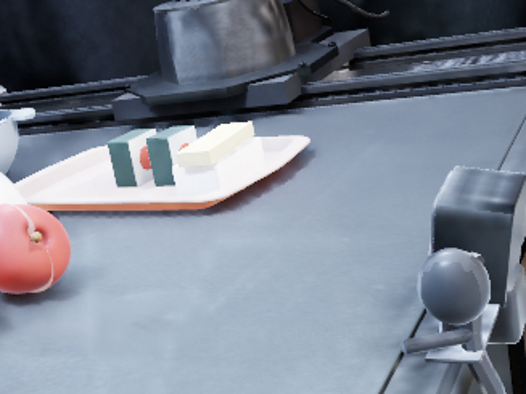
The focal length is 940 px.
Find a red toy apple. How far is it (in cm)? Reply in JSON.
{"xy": [21, 230], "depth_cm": 50.1}
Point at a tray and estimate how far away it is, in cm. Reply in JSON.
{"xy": [50, 184], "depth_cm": 76.2}
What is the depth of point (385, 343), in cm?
38.3
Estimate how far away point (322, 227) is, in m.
0.539
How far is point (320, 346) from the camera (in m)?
0.394
